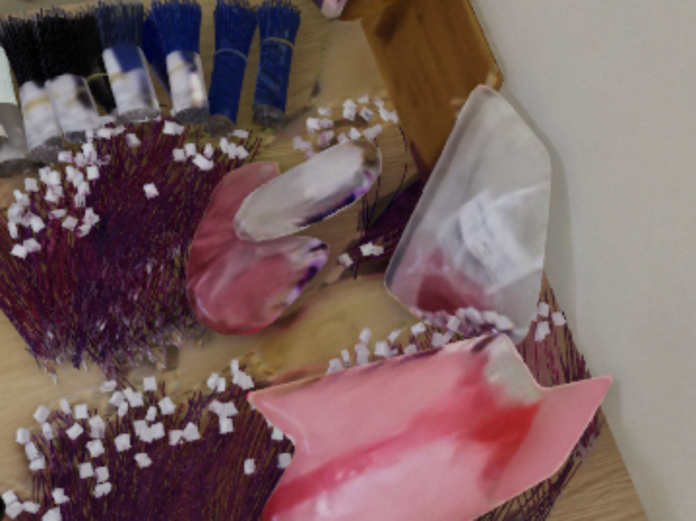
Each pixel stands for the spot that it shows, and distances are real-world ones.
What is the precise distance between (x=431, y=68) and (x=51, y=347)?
1.187ft

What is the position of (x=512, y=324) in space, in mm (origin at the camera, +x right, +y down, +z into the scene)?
(121, 47, 612)

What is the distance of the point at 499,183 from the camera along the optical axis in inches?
23.87

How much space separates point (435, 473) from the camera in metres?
0.554

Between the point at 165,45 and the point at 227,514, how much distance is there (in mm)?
371

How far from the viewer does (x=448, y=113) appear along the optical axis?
685 mm

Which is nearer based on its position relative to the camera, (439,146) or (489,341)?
(489,341)

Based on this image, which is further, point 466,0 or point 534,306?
point 466,0

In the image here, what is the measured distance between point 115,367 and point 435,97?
32.3cm

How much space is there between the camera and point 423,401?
567 mm

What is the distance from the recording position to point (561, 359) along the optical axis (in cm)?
64.1

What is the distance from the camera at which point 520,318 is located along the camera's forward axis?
609mm

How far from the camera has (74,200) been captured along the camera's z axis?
669mm

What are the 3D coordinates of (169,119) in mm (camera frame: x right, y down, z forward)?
(-142, -113, 722)

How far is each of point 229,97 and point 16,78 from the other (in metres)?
0.165

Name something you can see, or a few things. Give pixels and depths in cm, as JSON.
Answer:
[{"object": "blue wire bundles", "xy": [223, 91], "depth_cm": 70.8}]

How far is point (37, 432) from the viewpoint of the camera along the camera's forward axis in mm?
599

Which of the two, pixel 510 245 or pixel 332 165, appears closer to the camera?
pixel 510 245
